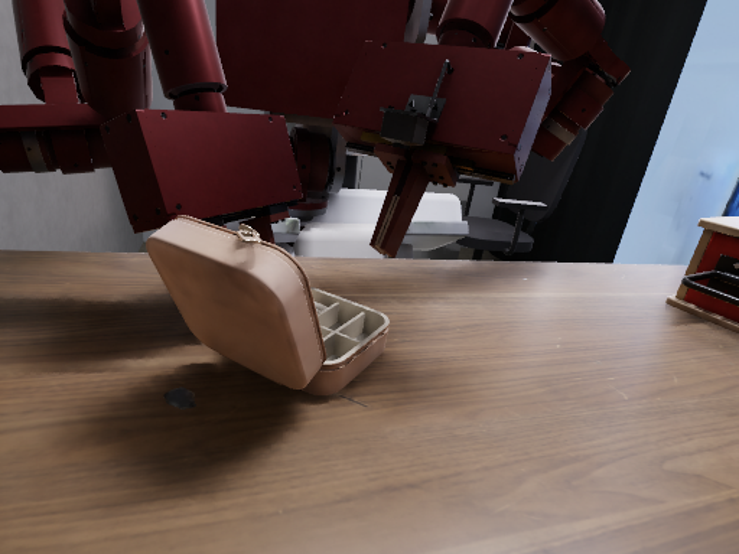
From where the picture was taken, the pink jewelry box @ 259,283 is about 8 in away.
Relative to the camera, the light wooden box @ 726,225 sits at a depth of 20 in.
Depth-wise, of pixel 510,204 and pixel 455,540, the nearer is pixel 455,540.
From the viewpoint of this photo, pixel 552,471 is 10 in away.
